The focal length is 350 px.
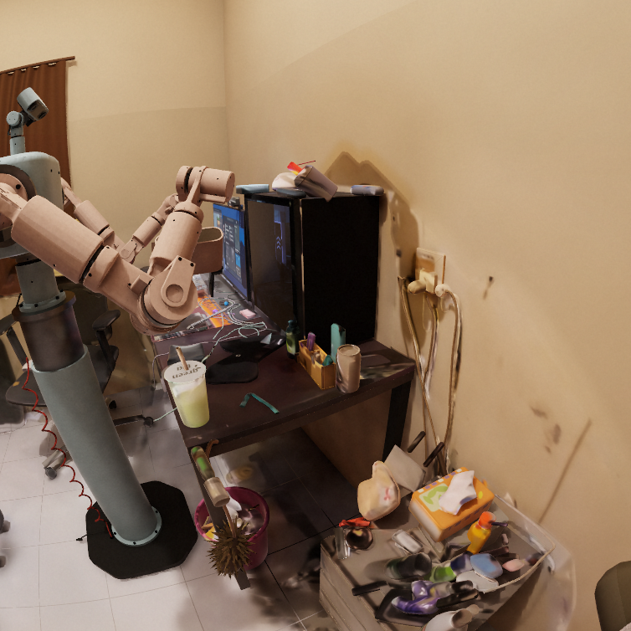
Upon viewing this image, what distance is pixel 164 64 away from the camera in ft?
4.717

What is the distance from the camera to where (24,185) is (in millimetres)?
471

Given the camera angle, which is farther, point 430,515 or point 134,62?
point 134,62

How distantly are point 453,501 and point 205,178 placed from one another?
2.566 ft

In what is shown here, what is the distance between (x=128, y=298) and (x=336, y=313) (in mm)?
577

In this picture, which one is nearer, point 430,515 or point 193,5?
point 430,515

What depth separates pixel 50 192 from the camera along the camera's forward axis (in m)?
0.579

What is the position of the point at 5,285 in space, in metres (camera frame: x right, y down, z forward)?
(-1.682, -0.140, 1.374)

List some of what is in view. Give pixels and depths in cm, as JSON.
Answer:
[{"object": "orange tissue box", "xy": [434, 506], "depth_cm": 60.8}, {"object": "beige green bottle", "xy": [213, 483], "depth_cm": 54.8}, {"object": "green drink cup", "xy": [195, 392], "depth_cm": 63.2}]

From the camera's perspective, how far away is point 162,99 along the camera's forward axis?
151.5cm

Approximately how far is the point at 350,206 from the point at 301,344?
0.361m

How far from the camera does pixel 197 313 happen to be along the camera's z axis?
1.193 metres

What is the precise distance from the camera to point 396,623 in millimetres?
492

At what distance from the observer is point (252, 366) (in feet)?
2.852

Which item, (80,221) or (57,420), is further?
(80,221)

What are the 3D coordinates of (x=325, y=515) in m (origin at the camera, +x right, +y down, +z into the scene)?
(0.051, 0.785, 1.229)

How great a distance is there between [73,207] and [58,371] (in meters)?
1.201

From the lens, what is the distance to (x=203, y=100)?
1.630m
